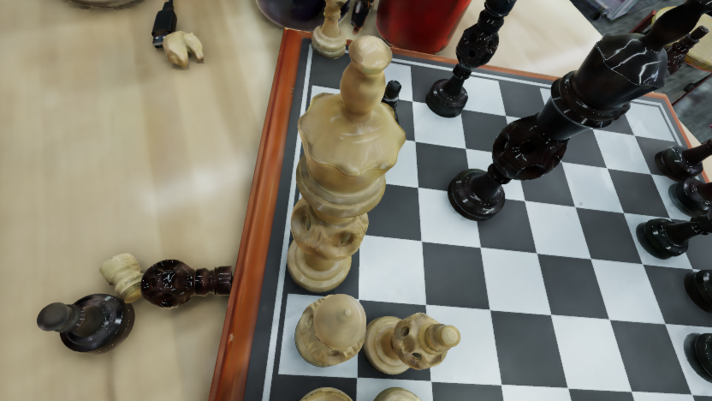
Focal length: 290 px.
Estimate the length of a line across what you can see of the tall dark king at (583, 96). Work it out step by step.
Physical size ≈ 2.7 cm
Edge pixels: (566, 74), (605, 126)
Size in pixels = √((605 - 566)² + (126 - 74)²) = 65 px
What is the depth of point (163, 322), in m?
0.162
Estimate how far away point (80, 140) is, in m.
0.198
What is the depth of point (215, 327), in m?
0.165
